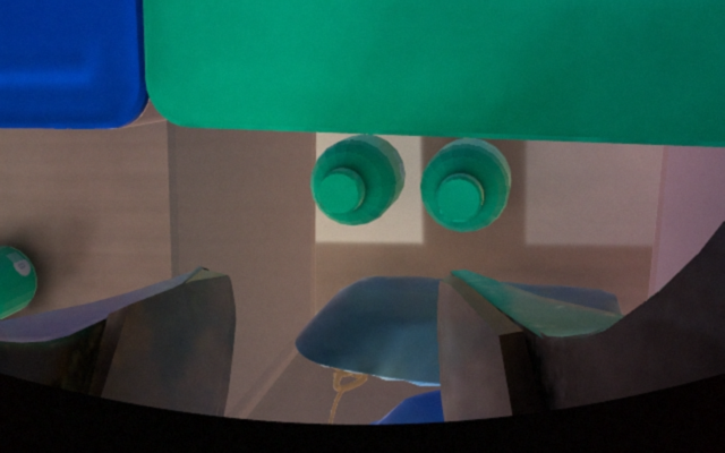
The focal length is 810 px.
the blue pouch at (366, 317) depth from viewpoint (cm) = 21.9
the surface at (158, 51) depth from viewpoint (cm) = 15.7
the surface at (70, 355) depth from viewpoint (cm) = 7.1
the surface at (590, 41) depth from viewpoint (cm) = 14.0
